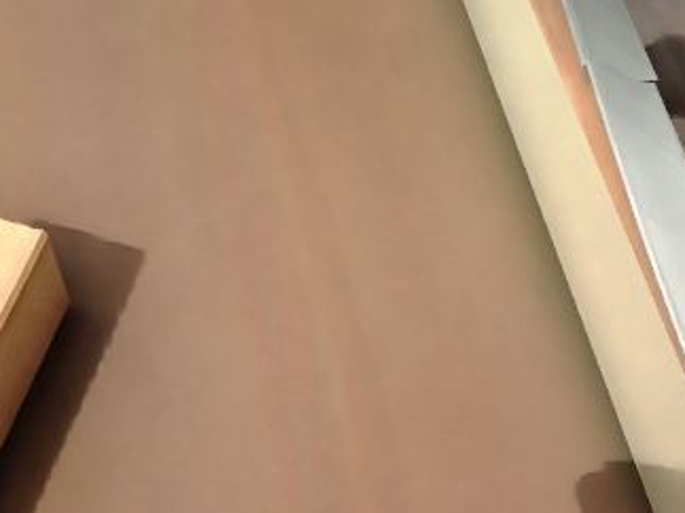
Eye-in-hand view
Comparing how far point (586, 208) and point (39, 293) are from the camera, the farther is point (586, 208).
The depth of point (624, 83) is 21.8 cm.
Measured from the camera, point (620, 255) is 20.8 cm away.
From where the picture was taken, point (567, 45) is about 23.3 cm away.
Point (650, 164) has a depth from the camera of 20.7 cm.
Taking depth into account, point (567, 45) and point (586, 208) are 4.4 cm apart.
